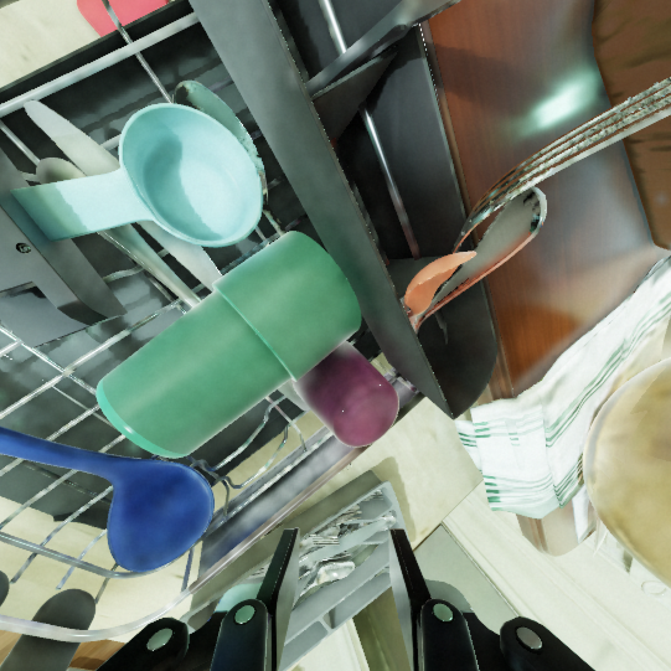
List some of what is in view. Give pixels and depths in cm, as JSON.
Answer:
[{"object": "green cup", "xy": [215, 380], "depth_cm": 12.5}, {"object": "striped towel", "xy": [558, 421], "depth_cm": 21.9}, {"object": "fork", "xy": [499, 195], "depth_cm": 9.4}, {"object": "blue utensil", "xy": [177, 519], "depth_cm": 20.5}]

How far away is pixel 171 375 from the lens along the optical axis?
12.1cm

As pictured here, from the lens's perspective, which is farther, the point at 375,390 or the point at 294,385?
the point at 294,385

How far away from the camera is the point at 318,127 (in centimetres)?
10.0

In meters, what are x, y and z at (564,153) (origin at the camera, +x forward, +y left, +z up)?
(0.077, -0.074, 0.057)

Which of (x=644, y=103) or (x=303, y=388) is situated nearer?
(x=644, y=103)

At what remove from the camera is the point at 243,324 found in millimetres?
130

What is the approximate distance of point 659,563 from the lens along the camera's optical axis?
0.591 ft

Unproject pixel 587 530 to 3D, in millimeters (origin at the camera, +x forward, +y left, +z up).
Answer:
(391, -473, -368)

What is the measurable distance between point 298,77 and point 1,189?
0.13m

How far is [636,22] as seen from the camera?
0.411 feet

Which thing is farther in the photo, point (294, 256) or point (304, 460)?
point (304, 460)

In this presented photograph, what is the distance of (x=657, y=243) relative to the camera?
22.2 cm

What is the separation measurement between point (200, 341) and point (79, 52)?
0.618 feet

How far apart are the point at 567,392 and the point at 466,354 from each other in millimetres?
127

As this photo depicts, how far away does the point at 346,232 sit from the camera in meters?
0.14

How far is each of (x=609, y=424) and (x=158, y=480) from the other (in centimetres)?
44.6

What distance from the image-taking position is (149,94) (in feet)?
0.61
